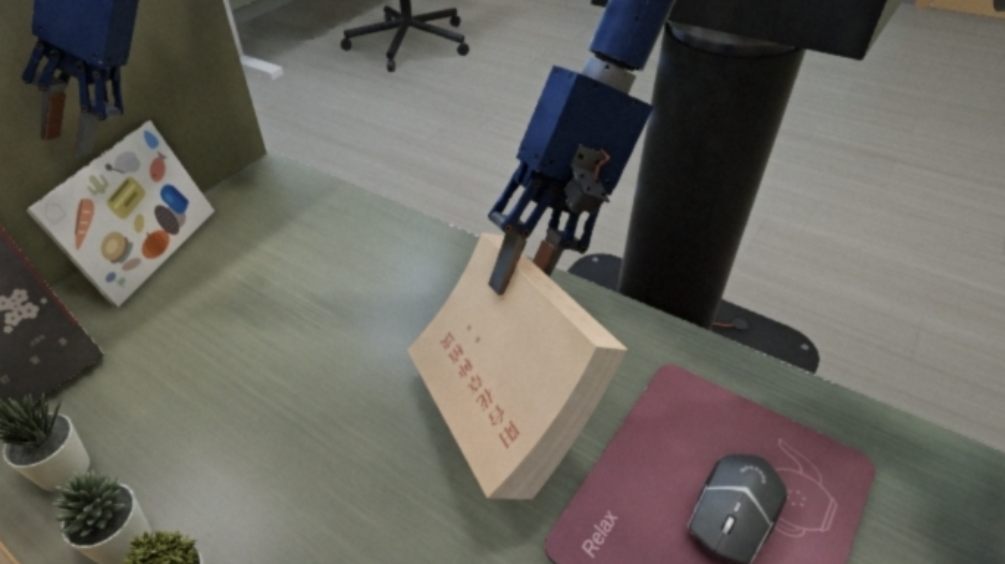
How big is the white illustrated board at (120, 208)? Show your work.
Actual size ~ 15.0 cm
Edges: (87, 164), (161, 262)
Size in pixels = sqrt((161 - 87)**2 + (262 - 164)**2) = 123 px
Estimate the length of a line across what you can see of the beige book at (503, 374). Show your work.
Actual size ~ 15.5 cm
Edges: (458, 445), (559, 288)
Size in pixels = sqrt((559 - 458)**2 + (445 - 288)**2) = 187 px
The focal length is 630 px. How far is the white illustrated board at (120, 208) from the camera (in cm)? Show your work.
Depth = focal length * actual size / size in pixels = 630 * 15.0 / 123 = 76.8 cm
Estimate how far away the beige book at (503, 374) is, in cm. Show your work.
Depth = focal length * actual size / size in pixels = 630 * 15.5 / 187 = 52.2 cm
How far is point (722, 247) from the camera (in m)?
0.86
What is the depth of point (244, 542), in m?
0.56
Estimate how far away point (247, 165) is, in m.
1.02
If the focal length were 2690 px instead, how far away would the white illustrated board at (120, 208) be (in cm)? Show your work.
Depth = focal length * actual size / size in pixels = 2690 * 15.0 / 123 = 328.0 cm
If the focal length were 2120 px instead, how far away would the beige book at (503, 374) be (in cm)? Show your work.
Depth = focal length * actual size / size in pixels = 2120 * 15.5 / 187 = 175.7 cm
